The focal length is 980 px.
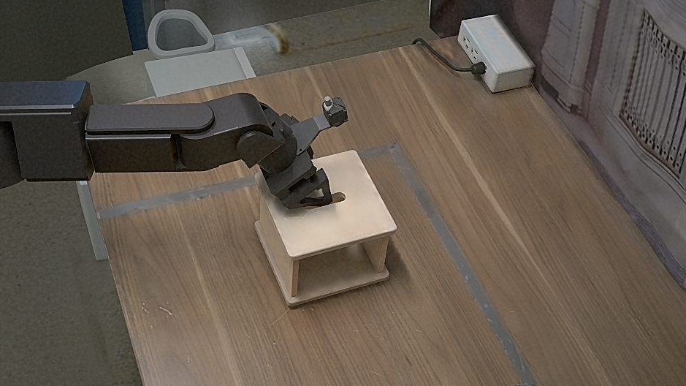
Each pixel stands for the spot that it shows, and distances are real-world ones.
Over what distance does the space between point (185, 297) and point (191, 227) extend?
4.82 inches

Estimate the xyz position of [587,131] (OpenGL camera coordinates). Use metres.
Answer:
(0.377, 0.094, -1.533)

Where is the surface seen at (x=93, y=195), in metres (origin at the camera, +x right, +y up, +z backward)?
(-0.368, -0.004, -1.438)

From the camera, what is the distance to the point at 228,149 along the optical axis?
1180 millimetres

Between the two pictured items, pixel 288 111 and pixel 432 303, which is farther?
pixel 288 111

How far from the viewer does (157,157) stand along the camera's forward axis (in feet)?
3.839

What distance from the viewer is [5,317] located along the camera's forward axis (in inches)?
90.76

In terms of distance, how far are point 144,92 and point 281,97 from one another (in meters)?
1.335

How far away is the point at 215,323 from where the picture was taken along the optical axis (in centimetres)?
130.4

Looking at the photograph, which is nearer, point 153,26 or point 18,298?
point 18,298

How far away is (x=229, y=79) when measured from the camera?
8.108 ft

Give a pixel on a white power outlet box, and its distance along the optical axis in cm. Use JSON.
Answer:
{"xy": [489, 33], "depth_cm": 165.8}

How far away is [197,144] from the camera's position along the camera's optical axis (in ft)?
3.789

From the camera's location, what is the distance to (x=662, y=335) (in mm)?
1336

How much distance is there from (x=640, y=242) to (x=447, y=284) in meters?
0.299

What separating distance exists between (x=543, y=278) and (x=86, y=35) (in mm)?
1843

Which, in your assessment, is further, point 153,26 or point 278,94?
point 153,26

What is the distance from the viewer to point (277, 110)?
1.578 meters
